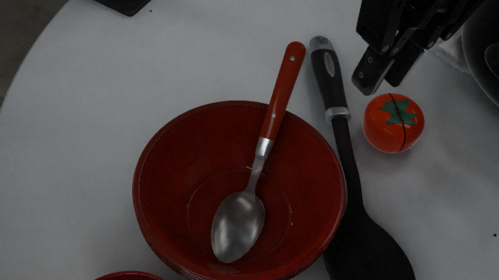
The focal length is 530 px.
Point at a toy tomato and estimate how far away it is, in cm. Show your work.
Location: (416, 117)
Edges: (404, 96), (413, 145)
Span in the image = √((413 − 404)² + (145 − 96)²) = 50 px
Real span ≈ 5.0 cm
Distance from the camera = focal length × real span ÷ span in the image = 530 × 5.0 ÷ 50 = 53.0 cm
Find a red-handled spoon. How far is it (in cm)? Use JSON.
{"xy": [231, 226], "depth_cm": 44.5}
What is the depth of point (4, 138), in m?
0.492
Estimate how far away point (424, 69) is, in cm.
60.0
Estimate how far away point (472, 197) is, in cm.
51.3
